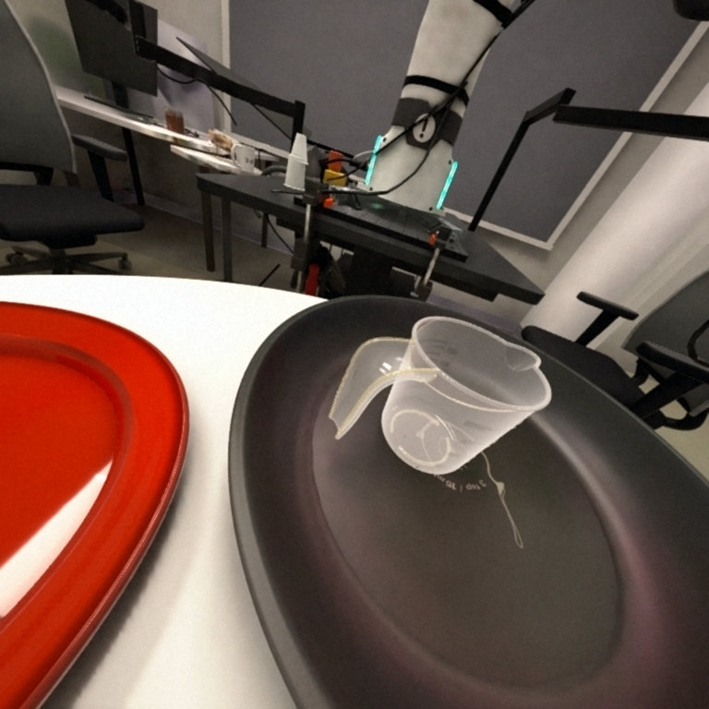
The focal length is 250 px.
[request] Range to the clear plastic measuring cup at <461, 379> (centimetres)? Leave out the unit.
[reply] 20.2
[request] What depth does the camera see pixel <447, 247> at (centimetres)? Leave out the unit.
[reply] 42.3
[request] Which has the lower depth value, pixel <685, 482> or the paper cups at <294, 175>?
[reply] pixel <685, 482>
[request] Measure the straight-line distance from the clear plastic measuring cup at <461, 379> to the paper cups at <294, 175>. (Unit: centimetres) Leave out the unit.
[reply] 54.7
